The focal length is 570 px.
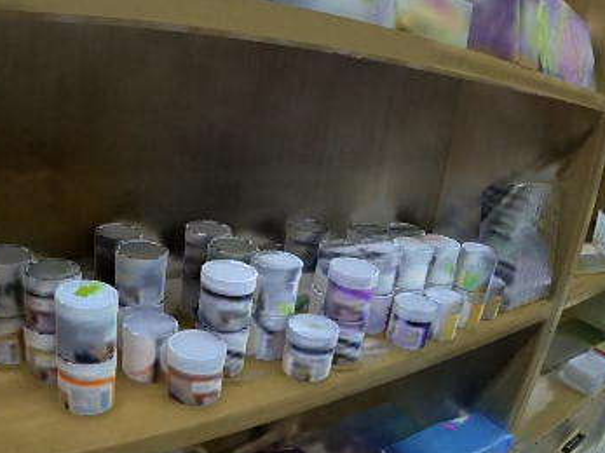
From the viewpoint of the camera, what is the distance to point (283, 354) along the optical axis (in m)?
0.579

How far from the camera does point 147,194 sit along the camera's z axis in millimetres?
681

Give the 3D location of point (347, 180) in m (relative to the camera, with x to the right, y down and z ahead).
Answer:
(0.072, -0.073, 0.890)

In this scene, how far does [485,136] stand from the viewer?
97.0 centimetres

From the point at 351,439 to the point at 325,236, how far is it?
53.8 centimetres

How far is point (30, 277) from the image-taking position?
438 millimetres

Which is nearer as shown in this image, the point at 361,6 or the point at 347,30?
the point at 347,30

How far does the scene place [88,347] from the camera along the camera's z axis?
0.420 meters

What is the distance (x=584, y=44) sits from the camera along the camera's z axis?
0.756 metres

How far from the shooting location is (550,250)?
0.865m

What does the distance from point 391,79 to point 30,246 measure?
1.945 feet

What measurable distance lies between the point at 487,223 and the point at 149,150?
20.23 inches

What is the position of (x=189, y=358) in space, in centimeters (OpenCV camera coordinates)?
(-9.6, 11.3, 46.8)

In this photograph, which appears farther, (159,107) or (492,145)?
(492,145)

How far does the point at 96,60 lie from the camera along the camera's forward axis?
22.98 inches

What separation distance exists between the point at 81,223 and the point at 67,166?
0.074 meters

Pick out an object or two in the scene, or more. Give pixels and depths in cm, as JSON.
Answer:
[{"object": "paint jar", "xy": [344, 297], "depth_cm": 57.6}]

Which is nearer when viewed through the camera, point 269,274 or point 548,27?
point 269,274
